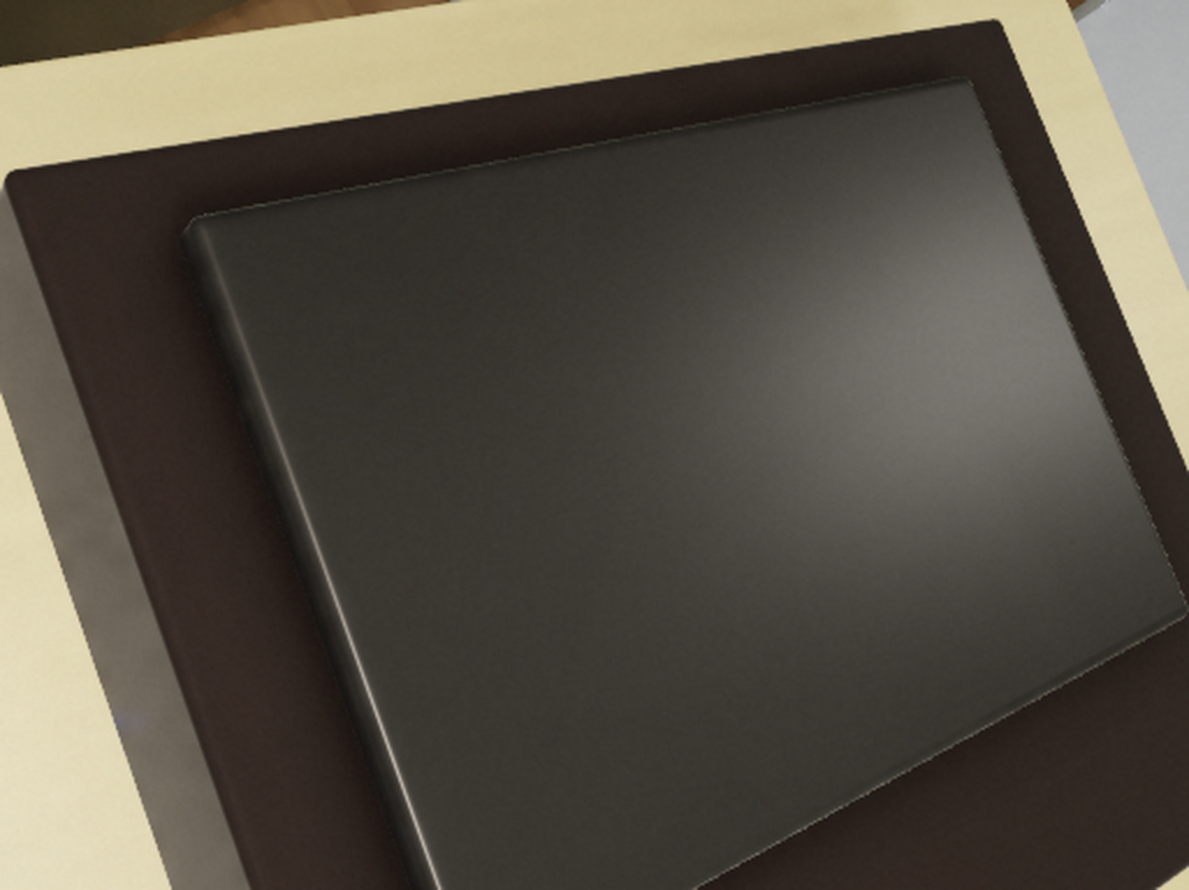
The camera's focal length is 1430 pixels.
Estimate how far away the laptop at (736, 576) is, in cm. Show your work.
True span: about 23.4 cm
Edge pixels: (582, 146), (823, 817)
Apparent span = sqrt((823 - 582)^2 + (817 - 146)^2) = 713 px
Distance = focal length * true span / apparent span = 1430 * 23.4 / 713 = 46.9 cm
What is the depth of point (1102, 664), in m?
0.562
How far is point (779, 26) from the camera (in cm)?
70.9
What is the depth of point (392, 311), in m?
0.431
